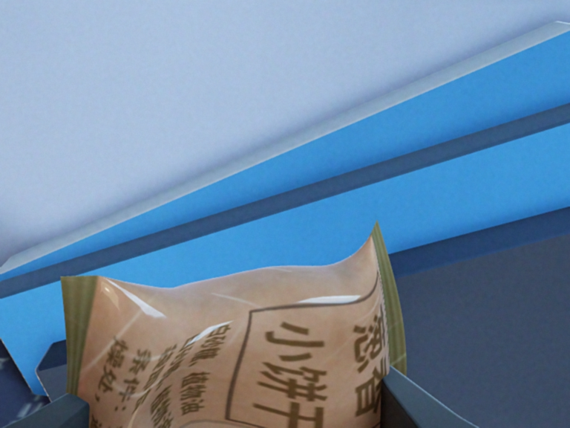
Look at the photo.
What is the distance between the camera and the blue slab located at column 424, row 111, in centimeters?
19.2 centimeters
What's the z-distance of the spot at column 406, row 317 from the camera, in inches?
7.2 inches
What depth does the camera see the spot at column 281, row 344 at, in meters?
0.093 meters
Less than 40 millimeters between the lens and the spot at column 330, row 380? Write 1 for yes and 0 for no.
0
